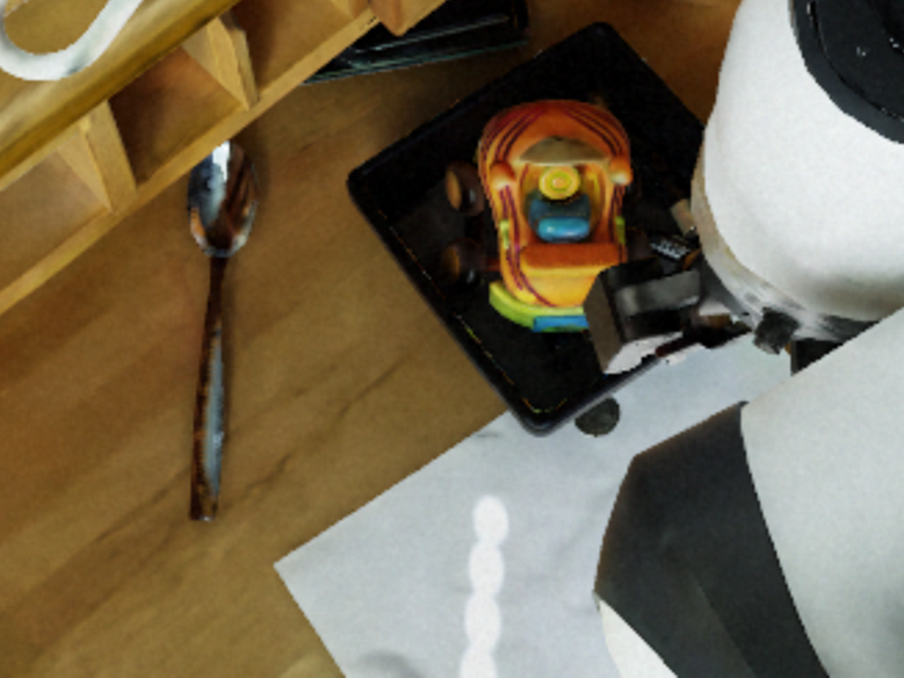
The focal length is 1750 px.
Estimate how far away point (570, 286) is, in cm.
86.3
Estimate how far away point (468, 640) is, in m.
0.845
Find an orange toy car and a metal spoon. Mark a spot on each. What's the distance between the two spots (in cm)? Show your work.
Orange toy car: at (579, 175), depth ≈ 88.5 cm
Metal spoon: at (225, 197), depth ≈ 95.1 cm
Difference in the image plane ≈ 18.5 cm
Depth difference = 95.1 - 88.5 = 6.6 cm
Total distance = √(difference in the image plane² + depth difference²) = √(18.5² + 6.6²) = 19.6 cm
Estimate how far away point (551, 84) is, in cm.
95.1
